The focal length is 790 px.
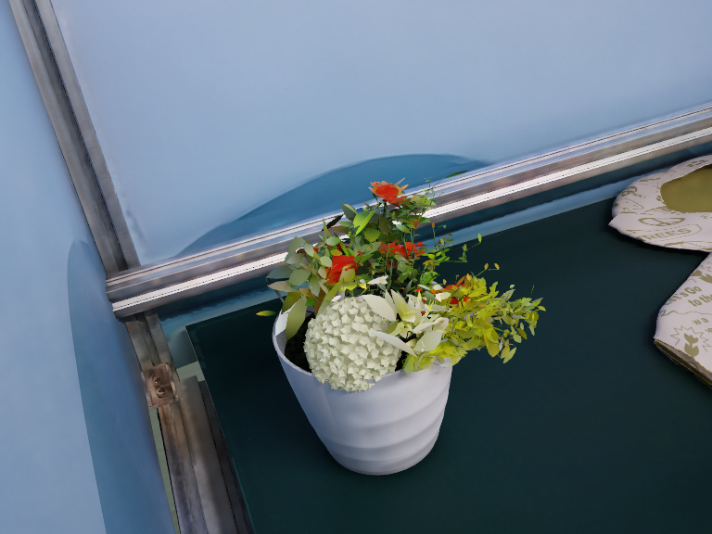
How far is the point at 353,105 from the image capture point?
2.401ft

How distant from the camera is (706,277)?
0.713m

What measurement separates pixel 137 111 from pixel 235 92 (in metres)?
0.086

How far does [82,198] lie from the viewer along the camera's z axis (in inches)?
26.13

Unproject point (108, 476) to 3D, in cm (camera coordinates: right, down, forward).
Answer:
(-13.2, 11.1, 42.0)

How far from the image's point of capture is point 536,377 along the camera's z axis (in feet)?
2.138

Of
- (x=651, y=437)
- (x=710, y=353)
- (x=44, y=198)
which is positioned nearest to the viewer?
(x=44, y=198)

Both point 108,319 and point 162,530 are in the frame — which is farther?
point 108,319

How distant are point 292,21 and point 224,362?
1.019 feet

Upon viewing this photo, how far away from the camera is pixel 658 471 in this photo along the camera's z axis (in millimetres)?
554

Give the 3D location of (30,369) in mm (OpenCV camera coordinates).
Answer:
(-128, 40, 311)

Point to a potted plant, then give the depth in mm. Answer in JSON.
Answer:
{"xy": [344, 333], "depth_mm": 496}

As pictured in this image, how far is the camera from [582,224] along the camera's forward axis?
844 mm

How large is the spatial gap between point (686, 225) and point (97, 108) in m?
0.563

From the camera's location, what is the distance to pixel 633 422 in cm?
59.6

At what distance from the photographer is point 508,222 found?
87.2 cm

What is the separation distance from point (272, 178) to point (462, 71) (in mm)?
207

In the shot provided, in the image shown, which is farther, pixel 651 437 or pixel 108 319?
pixel 108 319
